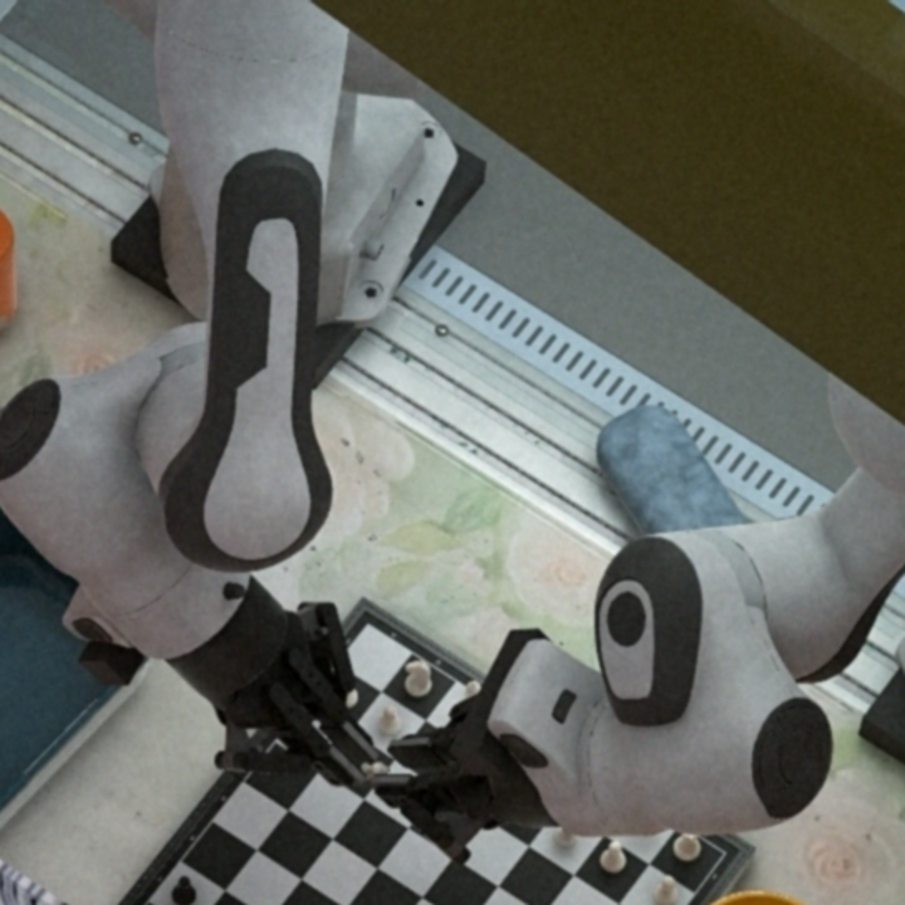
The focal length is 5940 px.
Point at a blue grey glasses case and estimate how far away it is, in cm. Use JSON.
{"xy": [666, 495], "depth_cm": 394.6}
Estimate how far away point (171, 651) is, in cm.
359.1
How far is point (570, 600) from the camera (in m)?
3.953
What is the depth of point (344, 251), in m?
3.938
